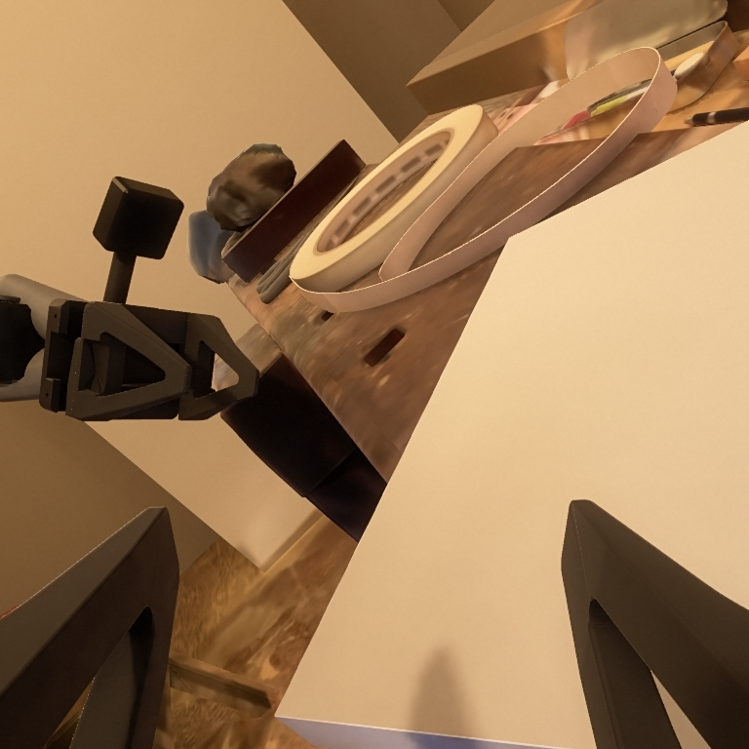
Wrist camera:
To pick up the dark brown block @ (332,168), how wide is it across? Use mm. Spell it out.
Forty-three millimetres
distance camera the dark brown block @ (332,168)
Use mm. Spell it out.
Nine hundred nineteen millimetres
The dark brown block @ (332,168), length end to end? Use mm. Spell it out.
Two hundred five millimetres
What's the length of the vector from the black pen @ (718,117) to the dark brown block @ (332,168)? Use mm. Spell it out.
Five hundred fifteen millimetres
